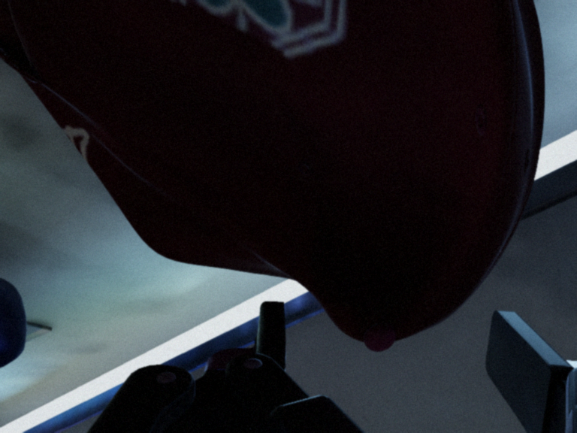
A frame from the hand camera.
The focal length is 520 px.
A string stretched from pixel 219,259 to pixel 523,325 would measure 130 mm.
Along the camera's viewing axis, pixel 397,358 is 294 mm out.
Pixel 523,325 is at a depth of 147 mm.
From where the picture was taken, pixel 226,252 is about 224 mm away.
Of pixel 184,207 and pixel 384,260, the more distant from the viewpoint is pixel 184,207.
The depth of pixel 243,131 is 192 mm.
